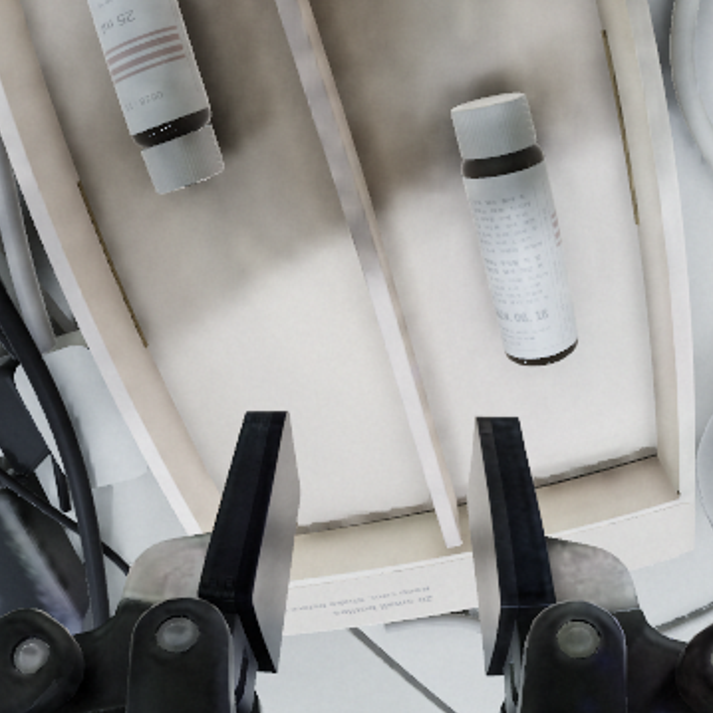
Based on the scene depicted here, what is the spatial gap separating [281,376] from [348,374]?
0.02m

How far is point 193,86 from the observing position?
0.16m

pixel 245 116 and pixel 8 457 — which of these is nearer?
pixel 245 116

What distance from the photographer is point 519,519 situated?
8.5 centimetres

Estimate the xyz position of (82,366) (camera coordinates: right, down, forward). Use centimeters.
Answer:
(-9.3, 0.4, 20.6)

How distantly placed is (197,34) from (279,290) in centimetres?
8.4

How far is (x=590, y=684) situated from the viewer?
2.41 inches

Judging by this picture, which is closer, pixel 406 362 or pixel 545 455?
pixel 406 362

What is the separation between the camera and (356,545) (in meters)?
0.24

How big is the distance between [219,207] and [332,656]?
21.9cm

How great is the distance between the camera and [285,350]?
0.21 m

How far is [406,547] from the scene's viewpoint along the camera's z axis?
0.758 feet

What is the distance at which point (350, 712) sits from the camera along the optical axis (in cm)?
31.8

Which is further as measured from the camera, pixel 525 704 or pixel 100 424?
pixel 100 424

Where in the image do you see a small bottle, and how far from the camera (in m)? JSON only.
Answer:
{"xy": [509, 261], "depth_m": 0.172}

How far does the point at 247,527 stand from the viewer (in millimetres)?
85

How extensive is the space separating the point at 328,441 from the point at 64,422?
0.09 metres

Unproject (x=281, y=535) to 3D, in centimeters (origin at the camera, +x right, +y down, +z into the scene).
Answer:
(-1.2, 2.7, 9.7)
